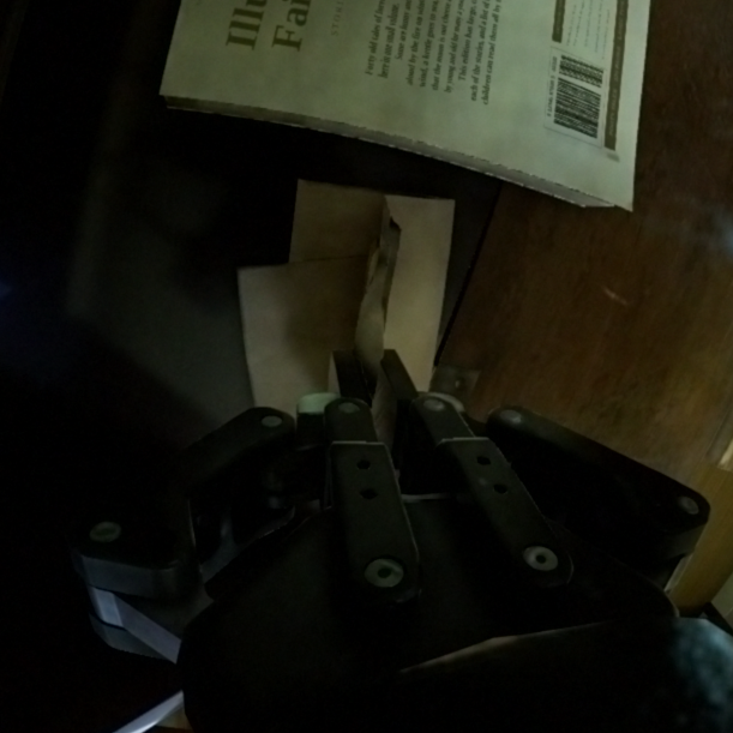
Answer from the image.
Give me the depth of the surface at (244, 118). Use a full sentence.
=> The camera is separated from the surface at (244, 118) by 0.198 m.
The surface at (277, 601) vs the surface at (160, 425): is the first one nearer the camera? Return a boolean.
=> true
What's the depth of the surface at (185, 28) in this frame? Use a full sentence.
=> Seen from the camera, the surface at (185, 28) lies at a depth of 0.157 m.
